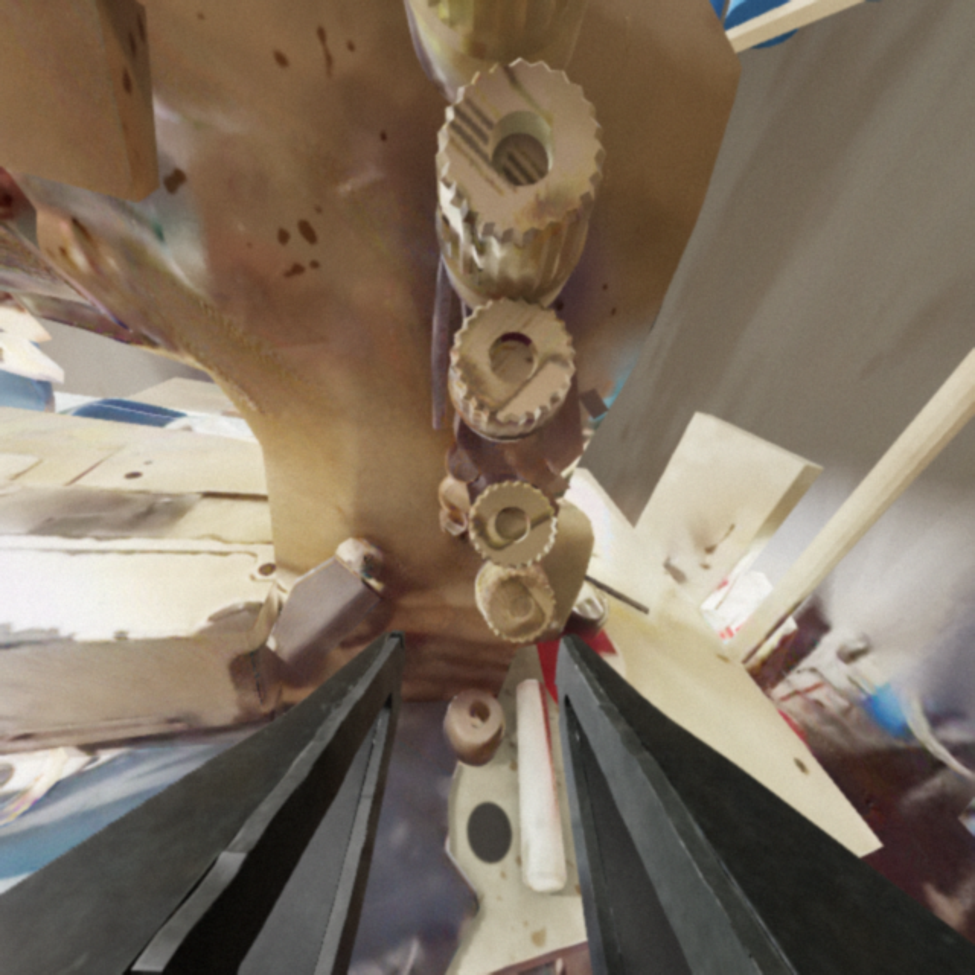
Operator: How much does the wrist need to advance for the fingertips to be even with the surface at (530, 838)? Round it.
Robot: 4 centimeters.
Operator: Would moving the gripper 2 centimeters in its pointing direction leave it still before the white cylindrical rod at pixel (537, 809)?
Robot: Yes.
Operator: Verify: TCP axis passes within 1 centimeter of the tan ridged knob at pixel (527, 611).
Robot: No.
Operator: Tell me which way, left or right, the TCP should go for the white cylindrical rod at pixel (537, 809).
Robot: Right.
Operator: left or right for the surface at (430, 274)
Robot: Left.
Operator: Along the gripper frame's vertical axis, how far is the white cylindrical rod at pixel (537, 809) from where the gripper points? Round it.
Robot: Down by 16 centimeters.
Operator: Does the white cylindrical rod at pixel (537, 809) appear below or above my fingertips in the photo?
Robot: Below.
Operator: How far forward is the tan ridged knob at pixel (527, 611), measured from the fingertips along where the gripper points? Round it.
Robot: 3 centimeters.
